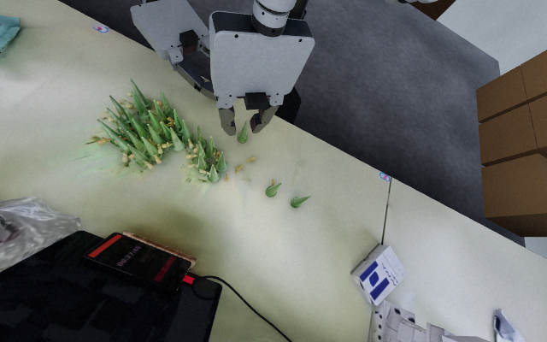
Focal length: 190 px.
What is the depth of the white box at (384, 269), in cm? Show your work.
True span ≈ 14.4 cm
Endpoints: (361, 293), (397, 257)
Apparent span = √((397 - 361)² + (293 - 257)²) = 51 px
Distance = focal length · true span / apparent span = 190 · 14.4 / 51 = 53.6 cm
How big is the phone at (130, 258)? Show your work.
True span ≈ 15.8 cm
Endpoints: (95, 245), (183, 278)
Apparent span = √((183 - 95)² + (278 - 245)²) = 94 px
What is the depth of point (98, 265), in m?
0.31
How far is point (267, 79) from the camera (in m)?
0.35
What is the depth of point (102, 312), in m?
0.26
